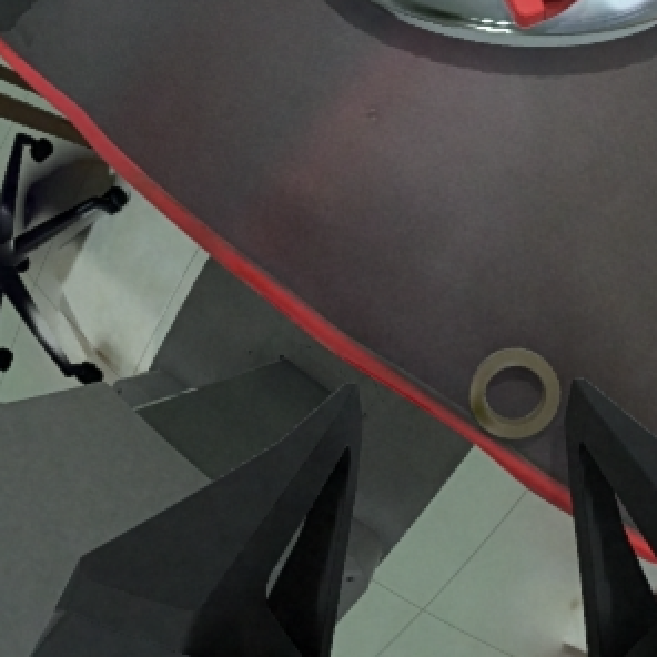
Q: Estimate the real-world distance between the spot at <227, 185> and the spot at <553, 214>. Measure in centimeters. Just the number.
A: 9.9
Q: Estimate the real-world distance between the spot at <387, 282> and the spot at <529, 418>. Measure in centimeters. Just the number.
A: 5.4
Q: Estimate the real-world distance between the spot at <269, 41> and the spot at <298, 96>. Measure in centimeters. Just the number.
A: 2.5
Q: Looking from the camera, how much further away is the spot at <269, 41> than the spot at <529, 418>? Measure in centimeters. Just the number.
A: 2.0
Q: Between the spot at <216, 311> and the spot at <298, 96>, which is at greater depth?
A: spot at <216, 311>
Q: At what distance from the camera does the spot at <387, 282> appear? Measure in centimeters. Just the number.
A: 14.0
